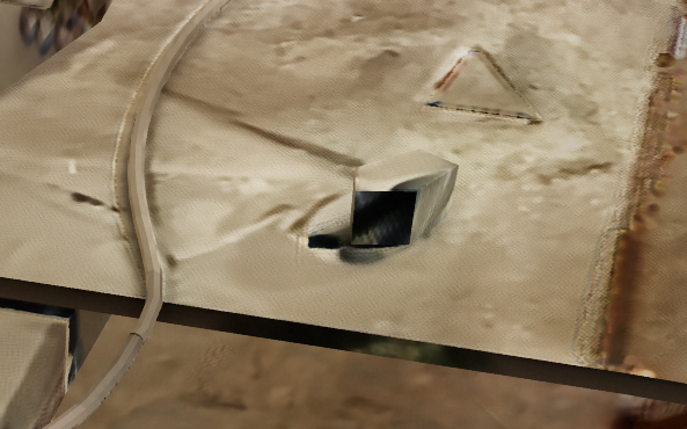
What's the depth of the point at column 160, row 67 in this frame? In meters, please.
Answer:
The depth of the point at column 160, row 67 is 1.40 metres.
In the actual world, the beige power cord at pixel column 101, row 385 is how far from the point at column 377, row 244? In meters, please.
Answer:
The point at column 377, row 244 lies at a distance from the beige power cord at pixel column 101, row 385 of about 0.20 metres.
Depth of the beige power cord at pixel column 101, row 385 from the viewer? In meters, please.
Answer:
The range from the camera to the beige power cord at pixel column 101, row 385 is 1.16 metres.
